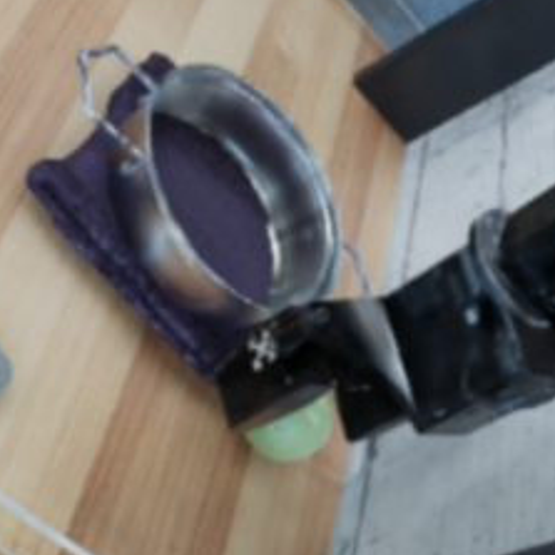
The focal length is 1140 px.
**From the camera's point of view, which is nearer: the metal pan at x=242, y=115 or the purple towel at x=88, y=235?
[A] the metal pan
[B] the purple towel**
[B]

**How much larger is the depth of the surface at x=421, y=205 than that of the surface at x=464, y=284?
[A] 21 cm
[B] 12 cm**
[A]

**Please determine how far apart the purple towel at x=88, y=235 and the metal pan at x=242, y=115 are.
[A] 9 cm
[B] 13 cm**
[A]

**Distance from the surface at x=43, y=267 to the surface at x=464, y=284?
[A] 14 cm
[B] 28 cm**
[A]

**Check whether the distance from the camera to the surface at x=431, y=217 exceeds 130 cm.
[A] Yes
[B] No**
[B]

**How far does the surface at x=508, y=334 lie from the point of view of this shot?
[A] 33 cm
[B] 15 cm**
[A]

